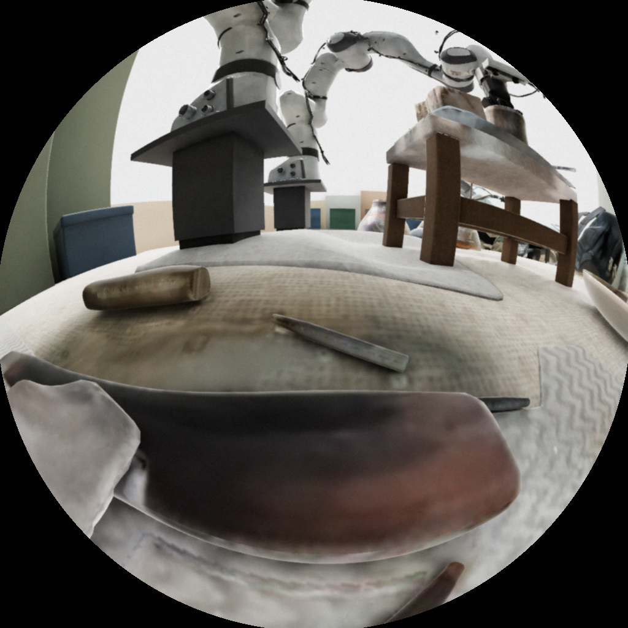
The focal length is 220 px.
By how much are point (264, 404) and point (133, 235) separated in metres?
1.45

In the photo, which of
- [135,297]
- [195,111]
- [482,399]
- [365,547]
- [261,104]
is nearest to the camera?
[365,547]

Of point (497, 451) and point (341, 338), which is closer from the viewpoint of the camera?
point (497, 451)

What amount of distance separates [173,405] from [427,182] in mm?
394

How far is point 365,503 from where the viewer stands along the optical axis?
3.5 centimetres

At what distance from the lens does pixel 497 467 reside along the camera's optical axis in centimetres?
3.4

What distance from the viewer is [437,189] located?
246mm

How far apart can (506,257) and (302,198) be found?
2.383 ft

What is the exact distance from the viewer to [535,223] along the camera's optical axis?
249 millimetres

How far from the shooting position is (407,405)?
6.2cm

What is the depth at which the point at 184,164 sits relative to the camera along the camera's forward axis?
0.760 feet

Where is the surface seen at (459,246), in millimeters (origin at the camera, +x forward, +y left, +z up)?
(664, -543, 250)

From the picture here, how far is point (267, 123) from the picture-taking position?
7.88 inches

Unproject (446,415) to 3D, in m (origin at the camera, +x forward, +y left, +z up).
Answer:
(0.055, -0.042, -0.032)

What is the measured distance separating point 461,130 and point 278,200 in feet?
2.02

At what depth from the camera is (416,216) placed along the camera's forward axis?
363 mm

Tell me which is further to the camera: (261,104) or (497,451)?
(261,104)
